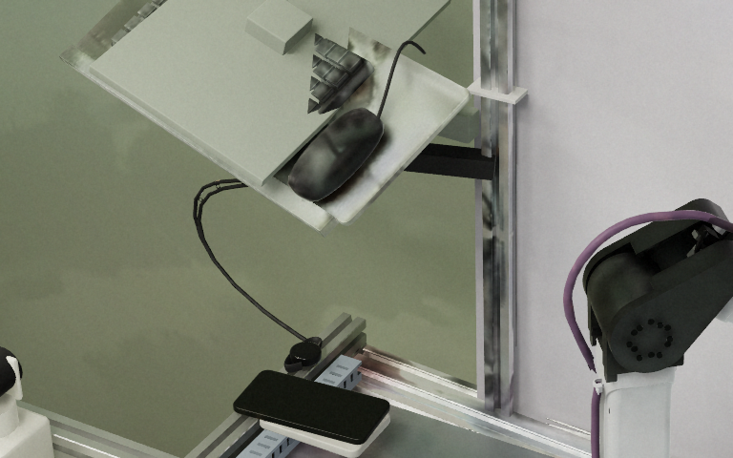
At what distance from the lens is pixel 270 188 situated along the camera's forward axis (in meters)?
1.843

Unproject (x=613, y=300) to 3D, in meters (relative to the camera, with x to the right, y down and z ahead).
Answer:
(0.188, 0.054, 1.495)

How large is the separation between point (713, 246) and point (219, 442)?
67.8 centimetres

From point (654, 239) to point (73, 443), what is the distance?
680mm

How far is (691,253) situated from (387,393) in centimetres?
64.0

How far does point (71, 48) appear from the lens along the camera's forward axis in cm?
212.7

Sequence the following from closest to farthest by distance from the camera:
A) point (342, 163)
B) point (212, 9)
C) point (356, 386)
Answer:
1. point (342, 163)
2. point (212, 9)
3. point (356, 386)

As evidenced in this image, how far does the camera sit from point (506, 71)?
1.842 m

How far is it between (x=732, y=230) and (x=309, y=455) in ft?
2.158

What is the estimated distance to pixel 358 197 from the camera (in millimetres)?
1788

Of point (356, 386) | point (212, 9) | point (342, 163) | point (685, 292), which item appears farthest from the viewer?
point (356, 386)

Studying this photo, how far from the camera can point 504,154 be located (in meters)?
1.889

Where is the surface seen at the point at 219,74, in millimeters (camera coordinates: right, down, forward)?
(-140, -146, 1868)

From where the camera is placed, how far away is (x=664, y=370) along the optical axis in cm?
151.8

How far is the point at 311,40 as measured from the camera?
1920 millimetres

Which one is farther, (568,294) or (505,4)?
(505,4)

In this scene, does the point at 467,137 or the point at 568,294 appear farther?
the point at 467,137

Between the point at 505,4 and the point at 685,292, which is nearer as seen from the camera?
the point at 685,292

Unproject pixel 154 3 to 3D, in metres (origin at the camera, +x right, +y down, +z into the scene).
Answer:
(-0.226, -0.240, 2.091)

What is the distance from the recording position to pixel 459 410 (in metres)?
2.073

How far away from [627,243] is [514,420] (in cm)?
54.2

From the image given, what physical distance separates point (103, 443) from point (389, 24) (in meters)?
0.501

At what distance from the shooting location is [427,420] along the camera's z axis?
2.049 meters
